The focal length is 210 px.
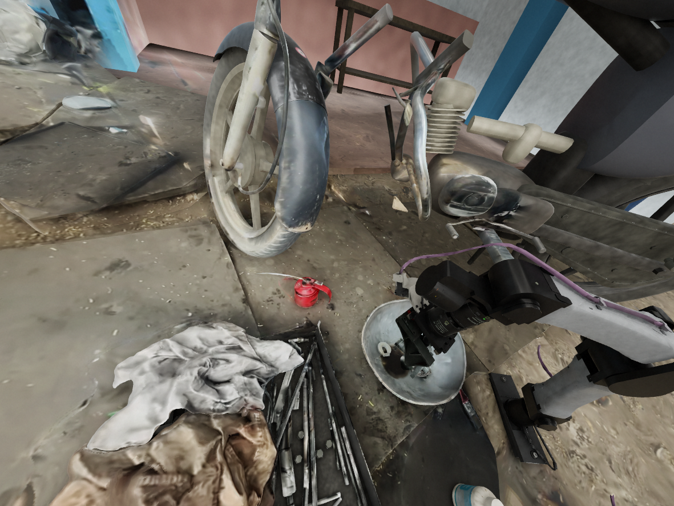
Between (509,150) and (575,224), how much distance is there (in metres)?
0.284

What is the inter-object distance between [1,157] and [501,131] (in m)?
1.579

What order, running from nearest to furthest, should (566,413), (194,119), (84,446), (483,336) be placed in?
(84,446), (566,413), (483,336), (194,119)

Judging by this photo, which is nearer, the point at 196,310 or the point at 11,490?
the point at 11,490

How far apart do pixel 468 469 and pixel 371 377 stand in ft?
0.980

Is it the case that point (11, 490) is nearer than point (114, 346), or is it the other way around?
point (11, 490)

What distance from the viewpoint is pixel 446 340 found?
391mm

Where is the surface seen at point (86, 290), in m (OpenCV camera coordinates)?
(-0.654, 0.103, 0.590)

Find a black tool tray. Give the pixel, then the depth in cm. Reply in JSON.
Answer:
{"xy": [327, 473], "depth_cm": 41.3}

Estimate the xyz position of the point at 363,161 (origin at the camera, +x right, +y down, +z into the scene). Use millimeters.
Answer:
(189, -598, 1430)

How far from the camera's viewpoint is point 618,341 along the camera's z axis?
0.904 feet

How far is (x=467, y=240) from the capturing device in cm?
111.0

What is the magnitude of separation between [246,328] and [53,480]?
36.2cm

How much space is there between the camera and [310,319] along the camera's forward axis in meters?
0.648

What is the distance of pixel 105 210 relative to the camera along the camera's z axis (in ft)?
2.435

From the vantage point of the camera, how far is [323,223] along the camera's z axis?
97.5 cm

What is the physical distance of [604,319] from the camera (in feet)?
0.858

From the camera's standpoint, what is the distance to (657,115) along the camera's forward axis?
37.2cm

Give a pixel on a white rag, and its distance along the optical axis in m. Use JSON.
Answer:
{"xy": [172, 369], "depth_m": 0.432}
